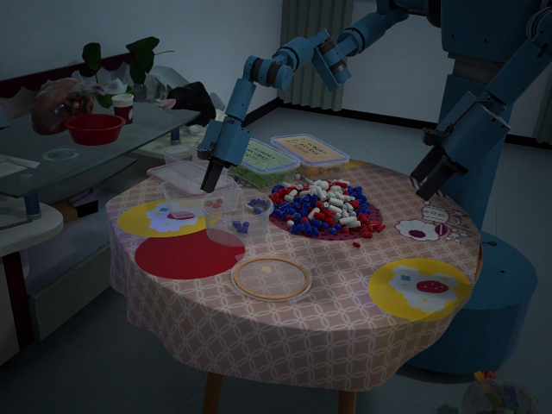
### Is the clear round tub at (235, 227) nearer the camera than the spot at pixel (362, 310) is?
No

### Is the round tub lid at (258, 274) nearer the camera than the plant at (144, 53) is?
Yes

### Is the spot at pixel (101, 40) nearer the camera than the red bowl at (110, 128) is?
No

